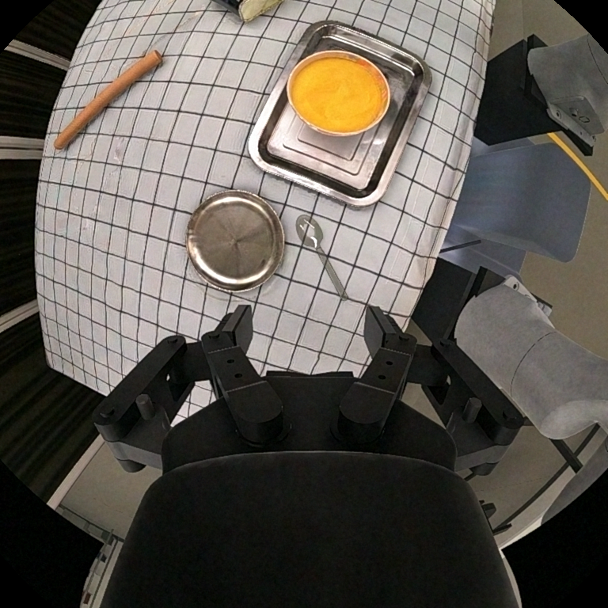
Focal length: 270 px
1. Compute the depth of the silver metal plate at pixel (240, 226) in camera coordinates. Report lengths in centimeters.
34.6
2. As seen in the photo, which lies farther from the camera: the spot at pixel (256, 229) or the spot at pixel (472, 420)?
spot at pixel (256, 229)
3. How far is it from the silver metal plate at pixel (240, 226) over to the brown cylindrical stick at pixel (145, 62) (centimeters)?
30.9
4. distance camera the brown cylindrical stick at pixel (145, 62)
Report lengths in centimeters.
23.4
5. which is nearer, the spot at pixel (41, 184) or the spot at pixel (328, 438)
spot at pixel (328, 438)
